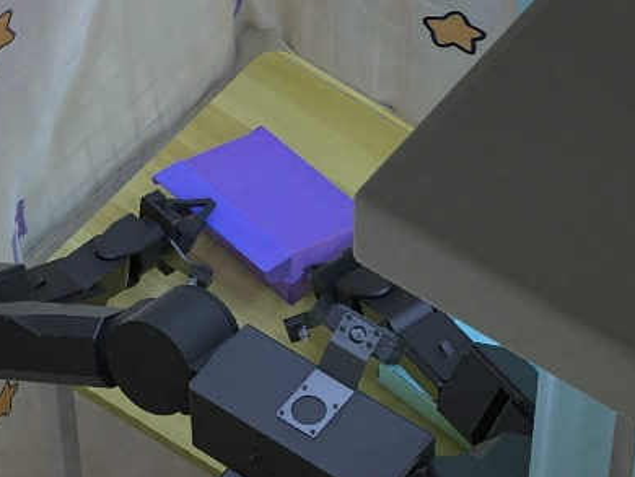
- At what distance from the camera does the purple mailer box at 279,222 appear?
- ~14.3 feet.
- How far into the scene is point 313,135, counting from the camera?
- ~15.0 feet.
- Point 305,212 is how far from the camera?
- ~14.4 feet.
